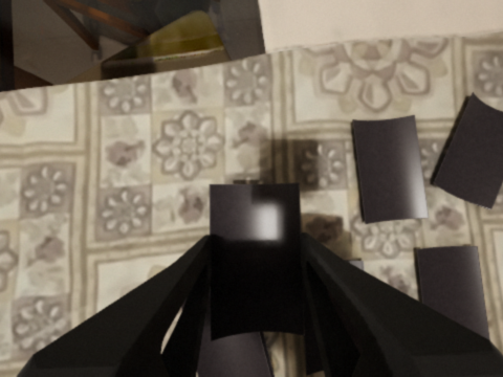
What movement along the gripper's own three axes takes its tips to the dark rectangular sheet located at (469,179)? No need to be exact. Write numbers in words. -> Eighteen centimetres right; one centimetre up; six centimetres forward.
